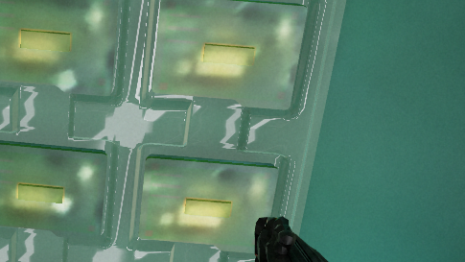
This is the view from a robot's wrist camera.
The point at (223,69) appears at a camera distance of 17.8 centimeters.
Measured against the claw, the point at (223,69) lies right.
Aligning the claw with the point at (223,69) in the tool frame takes 2.6 centimeters right and 1.9 centimeters down.
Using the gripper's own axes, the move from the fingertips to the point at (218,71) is 2.5 centimeters right, 2.0 centimeters down and 7.9 centimeters forward.
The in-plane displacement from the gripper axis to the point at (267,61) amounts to 3.6 centimeters right and 1.7 centimeters down.
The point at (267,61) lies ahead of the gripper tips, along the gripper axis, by 7.9 centimeters.
